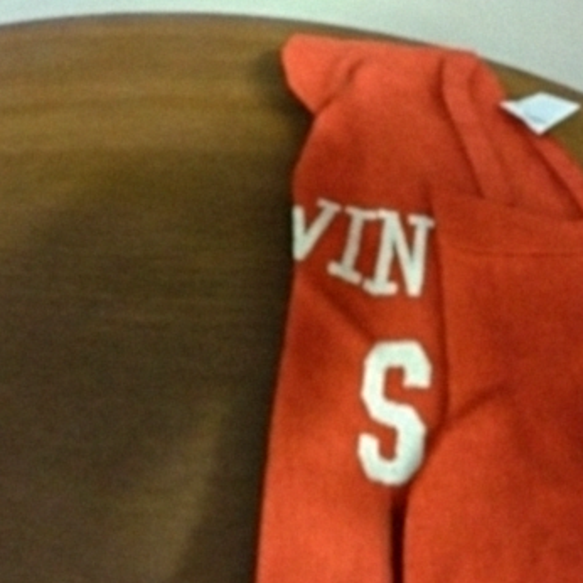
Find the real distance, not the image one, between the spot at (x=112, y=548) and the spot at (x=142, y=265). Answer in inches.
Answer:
roughly 4.2 inches
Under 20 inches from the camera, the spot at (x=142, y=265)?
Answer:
Yes.
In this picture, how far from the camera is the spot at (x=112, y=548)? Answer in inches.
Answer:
Looks like 5.3 inches.
